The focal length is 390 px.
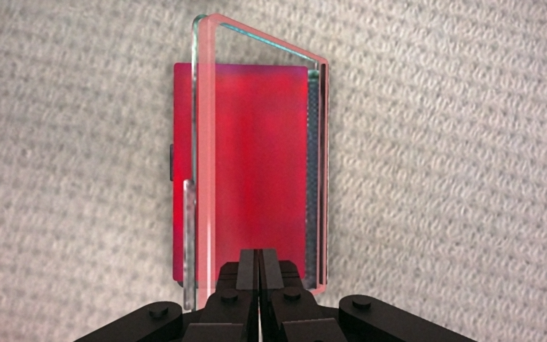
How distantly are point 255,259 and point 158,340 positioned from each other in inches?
1.95

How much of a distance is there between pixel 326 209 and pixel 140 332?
0.130 metres

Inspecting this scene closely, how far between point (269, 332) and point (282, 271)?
29 mm

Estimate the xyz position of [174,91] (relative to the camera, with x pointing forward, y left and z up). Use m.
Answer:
(0.207, 0.052, 0.042)

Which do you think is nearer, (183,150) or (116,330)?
(116,330)

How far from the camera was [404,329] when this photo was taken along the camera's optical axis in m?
0.093

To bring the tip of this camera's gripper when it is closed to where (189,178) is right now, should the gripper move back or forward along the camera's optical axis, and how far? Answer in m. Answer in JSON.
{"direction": "forward", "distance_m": 0.058}

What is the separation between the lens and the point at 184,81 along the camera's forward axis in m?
0.208

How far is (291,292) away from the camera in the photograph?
109 mm

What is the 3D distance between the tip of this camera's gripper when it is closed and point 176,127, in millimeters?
98

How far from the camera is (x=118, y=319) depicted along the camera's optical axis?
99 mm

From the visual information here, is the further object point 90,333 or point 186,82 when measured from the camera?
point 186,82

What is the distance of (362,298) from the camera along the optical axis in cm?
10.5

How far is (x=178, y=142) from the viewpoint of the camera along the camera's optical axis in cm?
20.6

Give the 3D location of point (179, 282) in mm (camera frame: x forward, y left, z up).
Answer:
(205, 49, -58)

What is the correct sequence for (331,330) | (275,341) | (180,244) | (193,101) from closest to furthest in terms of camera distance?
(331,330)
(275,341)
(193,101)
(180,244)

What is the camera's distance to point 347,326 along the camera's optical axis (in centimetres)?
10.2

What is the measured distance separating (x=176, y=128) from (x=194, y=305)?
0.097m

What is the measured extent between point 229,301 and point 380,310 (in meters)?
0.040

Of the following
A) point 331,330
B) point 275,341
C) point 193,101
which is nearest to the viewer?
point 331,330

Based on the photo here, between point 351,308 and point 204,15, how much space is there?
12.0 centimetres

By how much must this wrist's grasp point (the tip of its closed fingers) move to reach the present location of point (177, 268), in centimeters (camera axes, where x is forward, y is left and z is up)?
(5.5, 4.4, -0.9)

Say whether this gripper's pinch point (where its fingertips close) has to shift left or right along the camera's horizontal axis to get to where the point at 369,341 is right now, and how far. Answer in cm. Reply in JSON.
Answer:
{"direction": "right", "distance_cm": 3.0}

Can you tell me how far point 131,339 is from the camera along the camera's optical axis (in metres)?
0.090

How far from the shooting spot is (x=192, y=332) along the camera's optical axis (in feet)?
0.275

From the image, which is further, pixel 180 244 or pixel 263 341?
pixel 180 244

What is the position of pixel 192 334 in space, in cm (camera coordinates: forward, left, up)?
(8.3, 1.7, -3.5)
